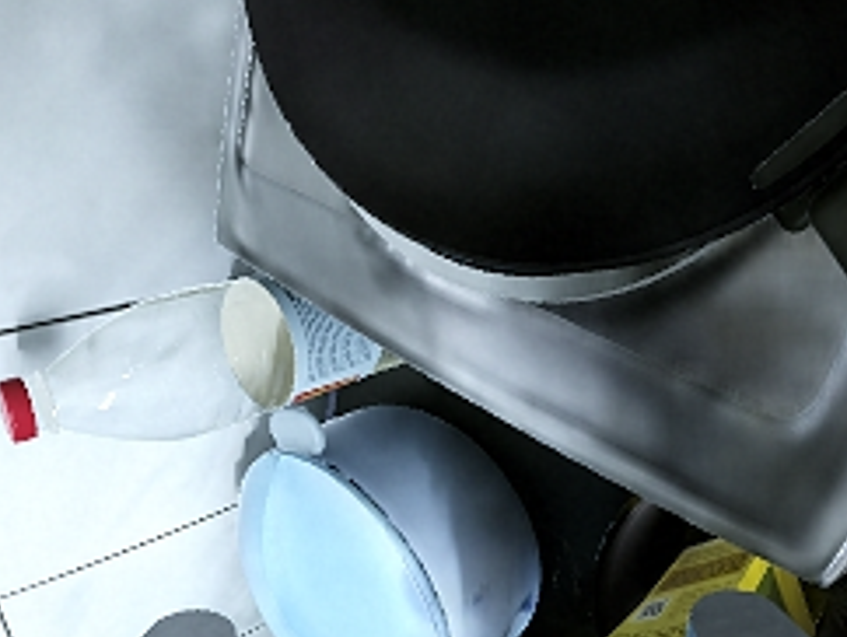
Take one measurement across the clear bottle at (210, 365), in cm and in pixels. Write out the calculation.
Real span ~ 7.3 cm
Edges: (185, 287), (231, 426)
Apparent span = sqrt((231 - 185)**2 + (426 - 287)**2) = 146 px
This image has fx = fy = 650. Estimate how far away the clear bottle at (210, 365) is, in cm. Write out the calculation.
Depth = focal length * real span / apparent span = 650 * 7.3 / 146 = 32.5 cm
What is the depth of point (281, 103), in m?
0.175
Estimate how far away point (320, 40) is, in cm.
18.6
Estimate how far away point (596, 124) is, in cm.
13.8
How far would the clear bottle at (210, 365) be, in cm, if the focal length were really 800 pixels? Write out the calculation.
Depth = focal length * real span / apparent span = 800 * 7.3 / 146 = 40.0 cm
